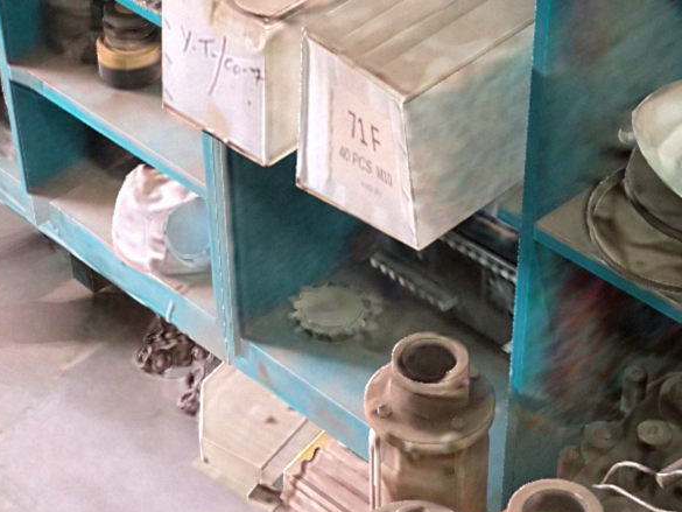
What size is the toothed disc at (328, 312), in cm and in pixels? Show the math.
Real size ≈ 9.1 cm
Endpoints: (293, 316), (365, 308)
Size in pixels = √((365 - 293)² + (316 - 308)²) = 72 px
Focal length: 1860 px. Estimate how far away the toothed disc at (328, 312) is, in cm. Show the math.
Depth = focal length · real size / size in pixels = 1860 · 9.1 / 72 = 235.1 cm
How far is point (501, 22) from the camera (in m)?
1.710
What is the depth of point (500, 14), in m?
1.722
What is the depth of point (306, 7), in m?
1.797
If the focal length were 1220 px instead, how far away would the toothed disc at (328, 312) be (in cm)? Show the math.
Depth = focal length · real size / size in pixels = 1220 · 9.1 / 72 = 154.2 cm
